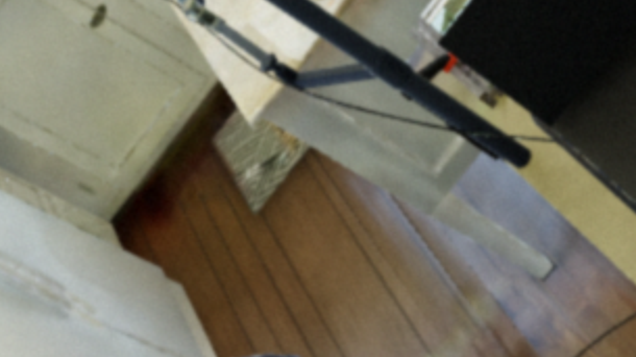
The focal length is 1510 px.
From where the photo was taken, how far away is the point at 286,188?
14.323ft

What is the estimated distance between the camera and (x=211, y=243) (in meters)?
4.53

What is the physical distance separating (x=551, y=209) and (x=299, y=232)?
3.054 feet

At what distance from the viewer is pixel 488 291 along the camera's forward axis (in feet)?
11.65

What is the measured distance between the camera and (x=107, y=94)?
15.367 ft

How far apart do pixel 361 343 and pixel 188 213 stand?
3.501ft

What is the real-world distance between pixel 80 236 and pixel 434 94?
2.23 m

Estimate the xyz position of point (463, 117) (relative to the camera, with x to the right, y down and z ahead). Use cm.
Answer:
(21.8, -9.1, 225.3)

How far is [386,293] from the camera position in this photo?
3830 millimetres

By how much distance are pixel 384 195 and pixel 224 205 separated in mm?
726

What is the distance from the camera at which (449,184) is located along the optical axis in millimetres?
3189

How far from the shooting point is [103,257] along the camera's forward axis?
424.2 centimetres

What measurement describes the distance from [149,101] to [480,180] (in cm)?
138.5

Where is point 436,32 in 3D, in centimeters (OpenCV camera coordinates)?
(20.4, -25.1, 259.3)

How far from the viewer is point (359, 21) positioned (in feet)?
9.62

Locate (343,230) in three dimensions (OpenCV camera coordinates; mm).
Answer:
(68, 141, 4081)

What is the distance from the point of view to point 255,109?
2.91m

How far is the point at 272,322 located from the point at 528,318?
943 millimetres
